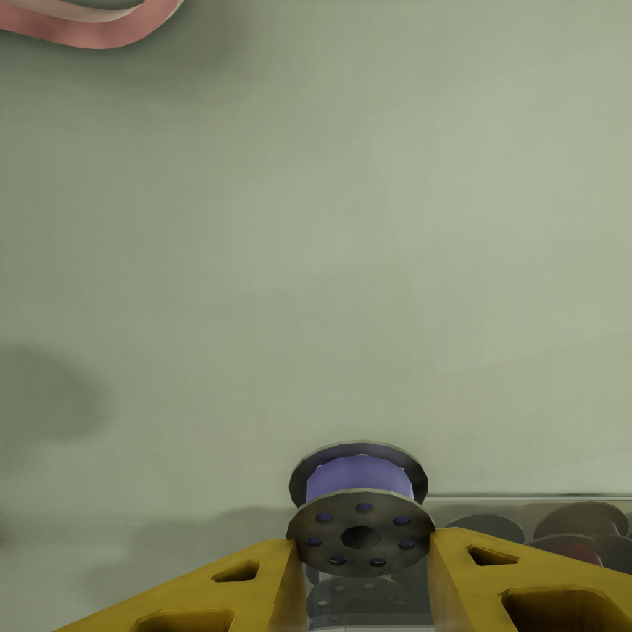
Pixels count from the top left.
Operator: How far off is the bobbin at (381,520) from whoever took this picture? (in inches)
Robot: 3.4 in.
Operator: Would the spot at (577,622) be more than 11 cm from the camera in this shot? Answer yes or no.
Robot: No.
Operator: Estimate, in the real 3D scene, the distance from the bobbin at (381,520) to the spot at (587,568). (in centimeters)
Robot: 2.6 cm.
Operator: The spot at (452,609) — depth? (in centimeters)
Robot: 7.5 cm.
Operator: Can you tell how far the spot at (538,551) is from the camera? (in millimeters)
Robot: 78 mm.
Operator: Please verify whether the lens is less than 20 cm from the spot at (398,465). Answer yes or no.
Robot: Yes.
